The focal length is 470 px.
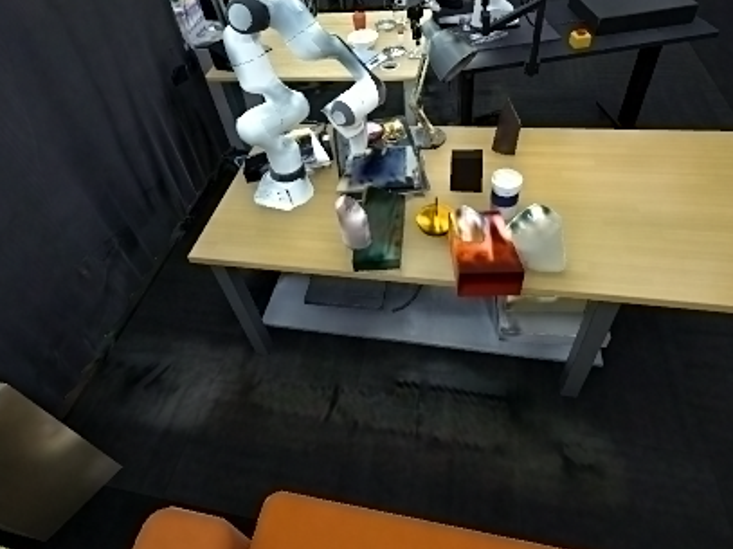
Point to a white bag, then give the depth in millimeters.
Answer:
[533,231], 1273 millimeters

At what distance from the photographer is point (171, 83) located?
2372 mm

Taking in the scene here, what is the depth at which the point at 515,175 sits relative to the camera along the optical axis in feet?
4.745

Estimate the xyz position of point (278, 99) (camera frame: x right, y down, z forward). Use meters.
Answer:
(-0.280, -0.554, 1.408)

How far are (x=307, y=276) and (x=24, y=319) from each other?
111.6 centimetres

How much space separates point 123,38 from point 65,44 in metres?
0.335

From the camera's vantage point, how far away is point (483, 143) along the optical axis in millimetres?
1797

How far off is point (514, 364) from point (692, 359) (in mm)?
669

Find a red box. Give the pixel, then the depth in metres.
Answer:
(485, 252), 1.316 metres

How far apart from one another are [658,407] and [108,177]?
2.414m

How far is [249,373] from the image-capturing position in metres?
2.035

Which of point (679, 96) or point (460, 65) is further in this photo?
point (679, 96)

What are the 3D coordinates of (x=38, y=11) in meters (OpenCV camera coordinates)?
(-1.205, -0.964, 1.578)

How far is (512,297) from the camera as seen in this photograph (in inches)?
72.55

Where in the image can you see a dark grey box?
(625, 0)

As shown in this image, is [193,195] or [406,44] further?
[193,195]

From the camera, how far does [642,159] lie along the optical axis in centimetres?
164.6

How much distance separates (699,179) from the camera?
155.7cm

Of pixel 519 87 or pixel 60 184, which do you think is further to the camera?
pixel 519 87

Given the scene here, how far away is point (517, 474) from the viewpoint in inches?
66.93
